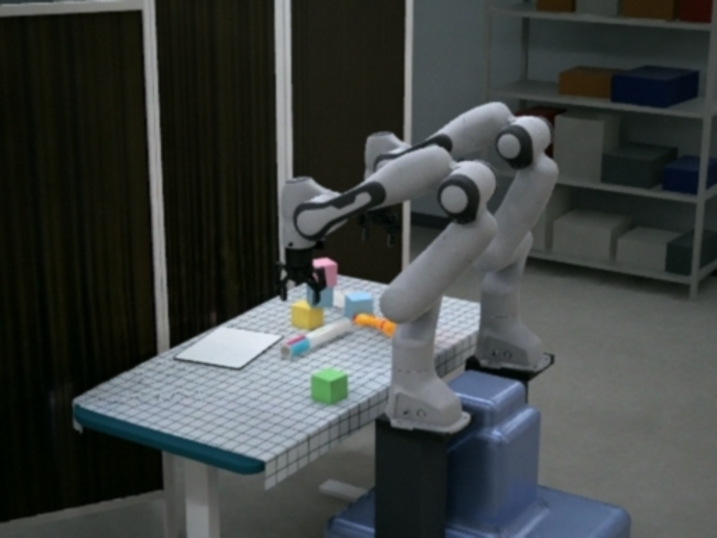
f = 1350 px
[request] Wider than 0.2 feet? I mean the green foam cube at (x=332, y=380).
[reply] Yes.
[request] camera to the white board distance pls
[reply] 13.2 feet.
